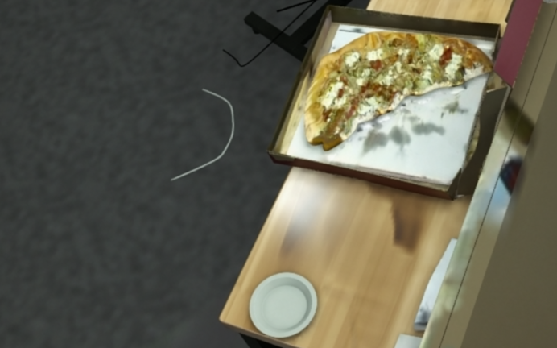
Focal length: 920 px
**Question:** From where this photo was taken, how far away is the white plate @ (290, 295), in feet?
**Answer:** 6.7

**Question:** Hey, which is nearer the camera, the spot at (398, 312) or the pizza @ (394, 68)?
**Answer:** spot at (398, 312)

**Question:** closer one? the spot at (378, 3) / the spot at (512, 328)
**Answer:** spot at (512, 328)

**Question:** How far from the camera would you say the spot at (423, 98) is, in feet?
**Answer:** 7.3

**Question:** Is the spot at (304, 179) located more distant from the camera compared to the spot at (511, 151)?
**Answer:** Yes

**Question:** Give me the depth of the spot at (407, 18). Give it in feet.
**Answer:** 7.6

**Question:** Not the pixel distance, the real one: how far is the pizza @ (394, 68) from the spot at (511, 151), in feet?
**Answer:** 2.2

